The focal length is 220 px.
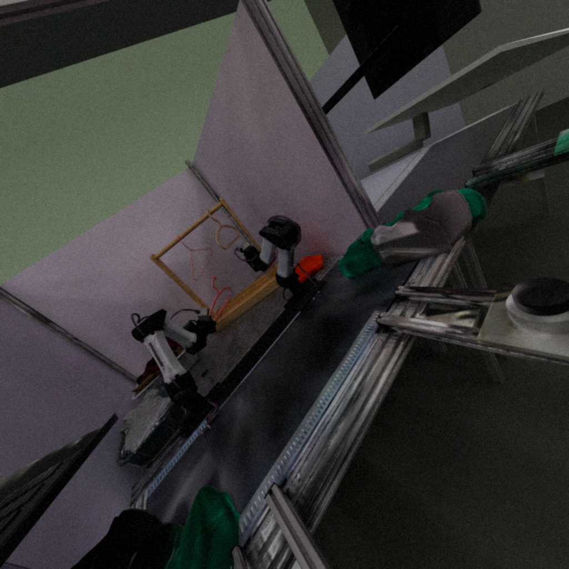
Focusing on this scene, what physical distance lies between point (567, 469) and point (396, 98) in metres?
2.11

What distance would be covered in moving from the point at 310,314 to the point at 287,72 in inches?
32.49

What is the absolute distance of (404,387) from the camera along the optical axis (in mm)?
1196

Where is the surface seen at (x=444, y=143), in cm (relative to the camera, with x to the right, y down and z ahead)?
(106.1, -93.9, 144.2)

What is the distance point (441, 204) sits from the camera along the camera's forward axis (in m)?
0.63

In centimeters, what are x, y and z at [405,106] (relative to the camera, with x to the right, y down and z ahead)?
(33.8, -49.8, 60.8)

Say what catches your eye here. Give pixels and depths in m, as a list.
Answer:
- grey cloth [134, 426]: 0.855 m
- dark tub [149, 447]: 0.756 m
- green cloth [362, 253]: 0.806 m

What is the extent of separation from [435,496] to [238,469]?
83.4cm

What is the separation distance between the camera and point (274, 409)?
0.61m

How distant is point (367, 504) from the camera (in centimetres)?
93.3

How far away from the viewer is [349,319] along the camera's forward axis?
2.303 feet

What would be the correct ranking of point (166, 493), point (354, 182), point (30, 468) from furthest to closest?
1. point (354, 182)
2. point (166, 493)
3. point (30, 468)

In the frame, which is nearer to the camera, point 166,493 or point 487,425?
point 166,493

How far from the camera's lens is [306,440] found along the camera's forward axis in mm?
495

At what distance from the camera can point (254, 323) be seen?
3.718 ft

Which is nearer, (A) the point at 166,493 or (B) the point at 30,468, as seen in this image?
(B) the point at 30,468

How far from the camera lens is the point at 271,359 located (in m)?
0.80

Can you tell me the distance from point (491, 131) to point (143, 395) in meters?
2.23
